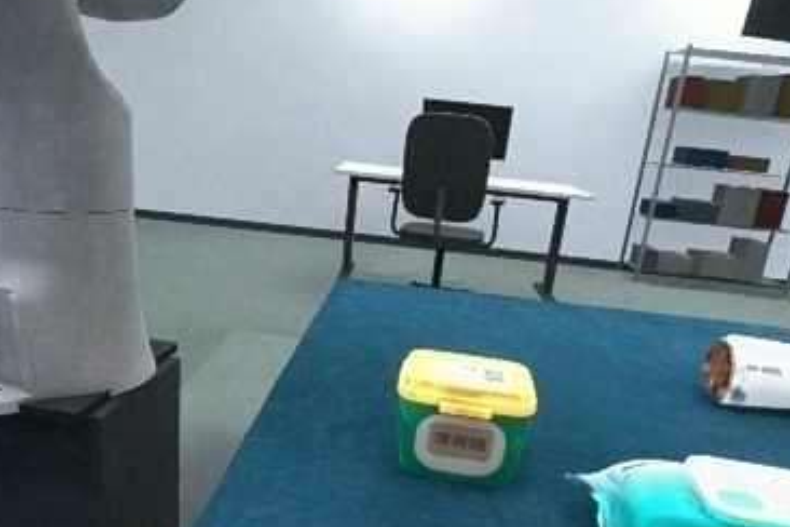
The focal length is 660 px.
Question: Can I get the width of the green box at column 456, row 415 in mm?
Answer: around 83mm

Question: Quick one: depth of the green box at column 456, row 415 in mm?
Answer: around 425mm

